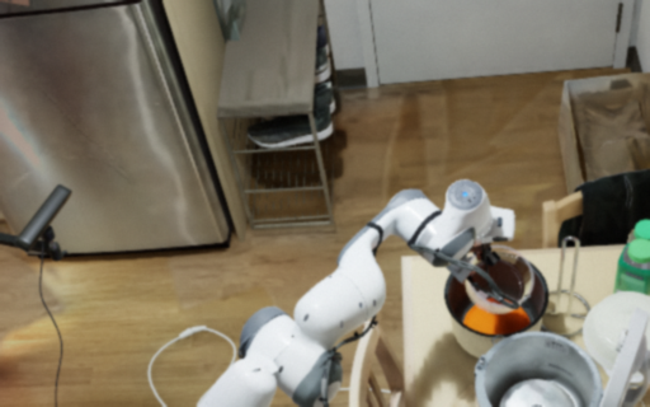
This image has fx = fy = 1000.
**Question:** 500 cm — is the surface at (411, 380) closer than that to the camera?
**Answer:** Yes

**Question:** 100 cm — is the metal stand at (588, 309) closer than that to the camera?
**Answer:** No

**Question:** 270 cm — is the surface at (446, 83) closer than that to the camera?
**Answer:** No

**Question:** 620 cm — is the wooden chair at (573, 209) closer than that to the camera?
**Answer:** Yes

**Question:** 210 cm — is the surface at (135, 296) closer than that to the camera?
**Answer:** No

**Question:** 890 cm — is the surface at (516, 153) closer than that to the camera?
**Answer:** Yes

**Question:** Is the surface at (469, 79) farther from the camera than the surface at (497, 296)?
**Answer:** Yes

